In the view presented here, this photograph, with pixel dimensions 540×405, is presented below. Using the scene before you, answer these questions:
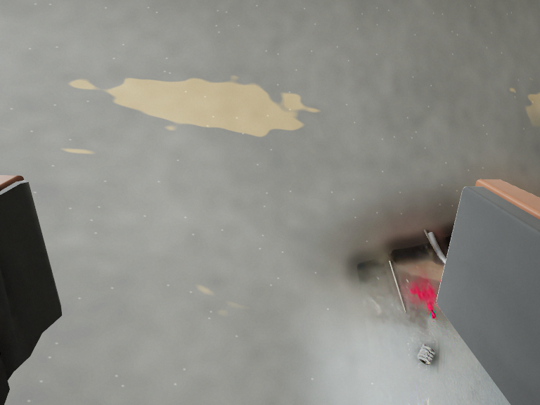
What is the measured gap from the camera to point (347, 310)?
797 millimetres

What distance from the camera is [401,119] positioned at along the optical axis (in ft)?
3.40

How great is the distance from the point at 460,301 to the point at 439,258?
88.5 centimetres

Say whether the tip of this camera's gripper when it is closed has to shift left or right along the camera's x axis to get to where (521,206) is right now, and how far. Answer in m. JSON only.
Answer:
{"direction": "right", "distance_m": 0.040}

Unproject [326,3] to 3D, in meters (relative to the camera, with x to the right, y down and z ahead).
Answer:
(0.187, -0.658, 1.221)

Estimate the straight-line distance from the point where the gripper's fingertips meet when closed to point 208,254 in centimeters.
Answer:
77.5

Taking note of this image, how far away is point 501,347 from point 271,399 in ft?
2.46

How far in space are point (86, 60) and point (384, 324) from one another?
3.373ft

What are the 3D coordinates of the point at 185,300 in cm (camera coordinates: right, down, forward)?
(-17.6, 20.6, 77.7)

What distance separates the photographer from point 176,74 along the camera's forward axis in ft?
3.40

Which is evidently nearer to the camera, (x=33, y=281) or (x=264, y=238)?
(x=33, y=281)

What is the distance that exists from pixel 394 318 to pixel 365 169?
371 mm

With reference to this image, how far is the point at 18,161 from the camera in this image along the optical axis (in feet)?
2.89

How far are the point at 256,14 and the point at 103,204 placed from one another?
0.76m

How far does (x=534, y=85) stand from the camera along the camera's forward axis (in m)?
1.14

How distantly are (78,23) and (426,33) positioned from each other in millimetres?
1076

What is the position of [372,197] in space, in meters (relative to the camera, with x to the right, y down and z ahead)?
(0.255, -0.011, 0.921)

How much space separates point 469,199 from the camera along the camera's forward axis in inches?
2.47

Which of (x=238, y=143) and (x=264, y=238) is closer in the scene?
(x=264, y=238)

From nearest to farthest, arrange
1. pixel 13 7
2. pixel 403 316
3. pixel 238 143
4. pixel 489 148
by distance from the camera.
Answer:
pixel 403 316, pixel 238 143, pixel 489 148, pixel 13 7

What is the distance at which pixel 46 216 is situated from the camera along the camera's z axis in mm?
829

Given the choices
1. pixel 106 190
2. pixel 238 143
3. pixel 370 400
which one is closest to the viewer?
pixel 370 400

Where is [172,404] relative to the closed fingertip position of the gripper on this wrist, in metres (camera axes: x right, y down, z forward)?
(-0.180, 0.371, 0.626)

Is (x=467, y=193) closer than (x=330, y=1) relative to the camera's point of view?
Yes

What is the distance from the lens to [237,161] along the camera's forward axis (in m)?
0.93

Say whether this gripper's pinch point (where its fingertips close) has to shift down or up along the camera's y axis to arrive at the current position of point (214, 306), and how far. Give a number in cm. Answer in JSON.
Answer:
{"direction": "down", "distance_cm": 20.9}

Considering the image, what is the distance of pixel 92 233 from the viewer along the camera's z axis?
0.82 meters
